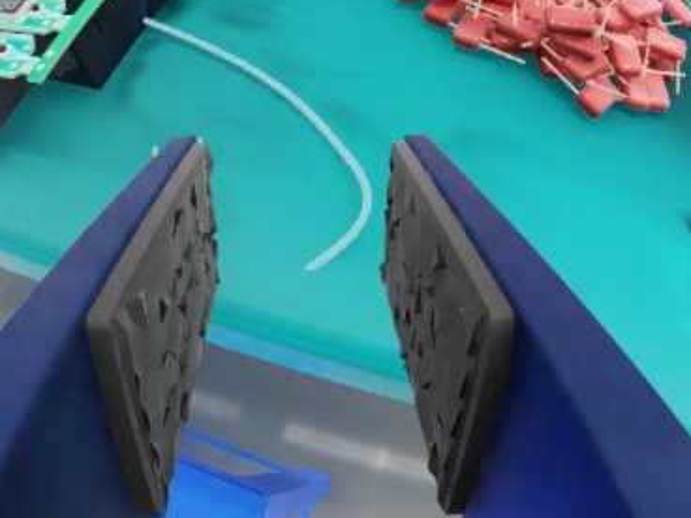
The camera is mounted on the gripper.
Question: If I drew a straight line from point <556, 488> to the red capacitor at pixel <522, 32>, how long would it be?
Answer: 16.1 cm.

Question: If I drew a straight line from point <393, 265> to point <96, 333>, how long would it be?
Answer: 5.2 cm.

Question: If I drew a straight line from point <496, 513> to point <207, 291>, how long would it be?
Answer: 5.4 cm.

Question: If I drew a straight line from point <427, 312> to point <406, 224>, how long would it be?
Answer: 1.6 cm.

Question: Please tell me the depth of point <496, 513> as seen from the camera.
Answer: 4.3 cm.

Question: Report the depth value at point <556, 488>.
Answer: 3.2 cm.

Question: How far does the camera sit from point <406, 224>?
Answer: 7.3 cm.

